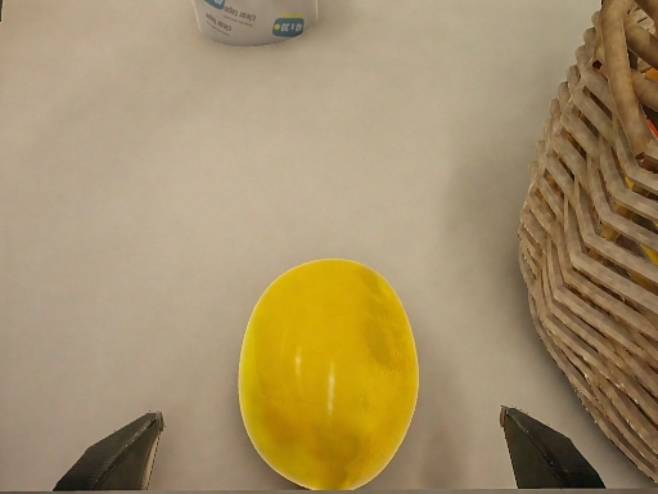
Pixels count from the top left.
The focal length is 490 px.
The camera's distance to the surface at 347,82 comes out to 29.8 cm.
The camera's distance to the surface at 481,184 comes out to 23.4 cm.
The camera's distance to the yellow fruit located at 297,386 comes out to 11.6 cm.
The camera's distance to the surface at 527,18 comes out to 34.4 cm.
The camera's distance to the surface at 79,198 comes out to 23.7 cm.
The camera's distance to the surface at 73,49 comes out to 33.9 cm.
